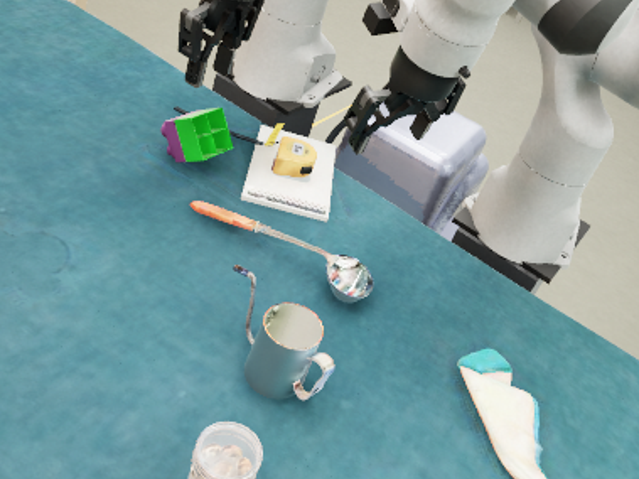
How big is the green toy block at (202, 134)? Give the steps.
Actual size ≈ 6.9 cm
Edge pixels: (180, 142), (227, 127)
Apparent size = √((227 - 180)² + (142 - 127)²) = 49 px
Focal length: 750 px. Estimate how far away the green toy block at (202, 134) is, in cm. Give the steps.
Depth = focal length · actual size / apparent size = 750 · 6.9 / 49 = 105.6 cm
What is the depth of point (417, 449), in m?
0.787
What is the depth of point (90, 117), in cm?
108.8
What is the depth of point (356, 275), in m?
0.953
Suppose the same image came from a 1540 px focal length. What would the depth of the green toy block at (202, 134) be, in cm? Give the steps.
Depth = focal length · actual size / apparent size = 1540 · 6.9 / 49 = 216.9 cm
